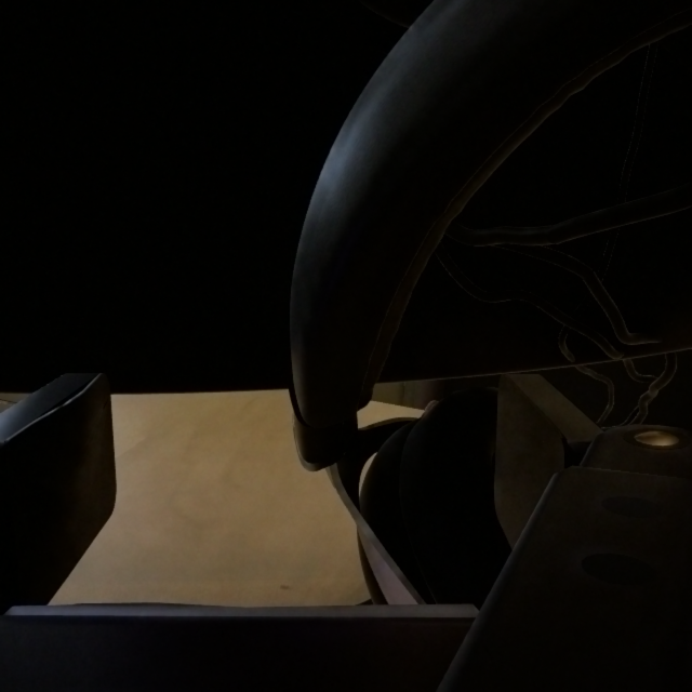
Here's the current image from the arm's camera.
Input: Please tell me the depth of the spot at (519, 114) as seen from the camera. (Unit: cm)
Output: 12.7
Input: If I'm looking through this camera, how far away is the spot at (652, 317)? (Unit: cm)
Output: 40.2
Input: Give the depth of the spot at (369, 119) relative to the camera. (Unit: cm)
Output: 14.1
